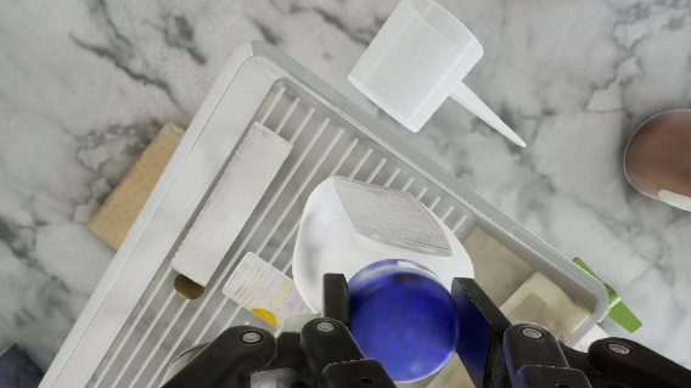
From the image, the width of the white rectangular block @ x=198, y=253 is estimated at 2 cm.
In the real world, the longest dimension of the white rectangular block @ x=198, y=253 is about 10 cm.
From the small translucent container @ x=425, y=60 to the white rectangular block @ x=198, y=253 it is 15 cm.
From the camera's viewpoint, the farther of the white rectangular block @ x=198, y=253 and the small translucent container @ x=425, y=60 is the white rectangular block.
